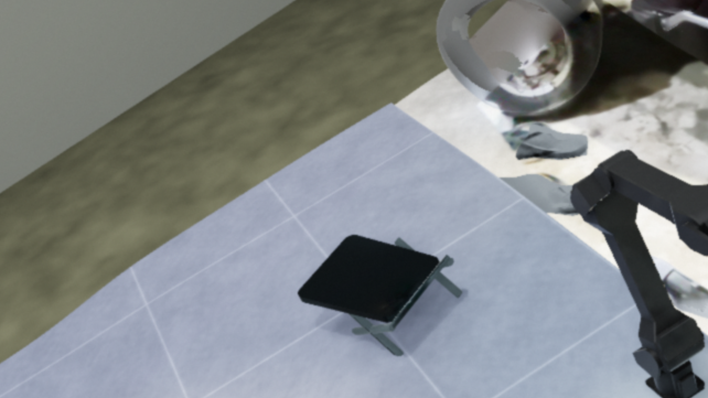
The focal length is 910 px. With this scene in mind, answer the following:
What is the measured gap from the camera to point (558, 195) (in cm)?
210.6

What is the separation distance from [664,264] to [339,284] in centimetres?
59.7

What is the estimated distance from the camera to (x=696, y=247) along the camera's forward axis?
1.019 meters

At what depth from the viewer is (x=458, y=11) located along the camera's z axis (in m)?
2.554

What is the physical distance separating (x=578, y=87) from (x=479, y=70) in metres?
0.297

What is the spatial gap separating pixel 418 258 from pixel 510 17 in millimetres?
957

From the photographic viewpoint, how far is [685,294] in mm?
1434

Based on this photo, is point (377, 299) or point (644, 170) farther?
point (377, 299)

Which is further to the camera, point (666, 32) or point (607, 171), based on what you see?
point (666, 32)

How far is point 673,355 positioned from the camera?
1.288 metres

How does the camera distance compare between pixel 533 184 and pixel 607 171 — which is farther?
pixel 533 184

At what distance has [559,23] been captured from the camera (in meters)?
2.221

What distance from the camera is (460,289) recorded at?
5.678 feet

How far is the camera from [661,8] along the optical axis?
2.142 meters

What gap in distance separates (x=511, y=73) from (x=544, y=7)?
0.864ft

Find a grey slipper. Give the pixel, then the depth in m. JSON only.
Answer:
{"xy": [543, 148], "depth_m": 2.232}

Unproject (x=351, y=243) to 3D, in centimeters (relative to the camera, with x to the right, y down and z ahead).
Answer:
(-0.5, 8.8, 181.6)

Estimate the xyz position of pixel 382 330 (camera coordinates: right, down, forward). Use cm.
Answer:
(5.1, 23.9, 164.6)

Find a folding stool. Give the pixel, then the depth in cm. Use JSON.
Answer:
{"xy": [355, 289], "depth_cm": 170.4}
